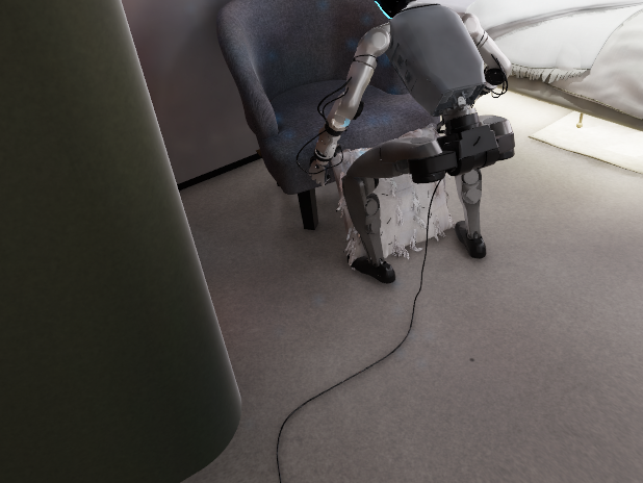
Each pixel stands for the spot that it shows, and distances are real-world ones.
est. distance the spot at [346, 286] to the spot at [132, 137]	3.6 ft.
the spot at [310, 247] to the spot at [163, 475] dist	3.3 ft.
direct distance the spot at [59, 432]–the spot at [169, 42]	5.4 ft.
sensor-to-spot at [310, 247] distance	6.9 ft.
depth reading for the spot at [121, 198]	3.1 ft.
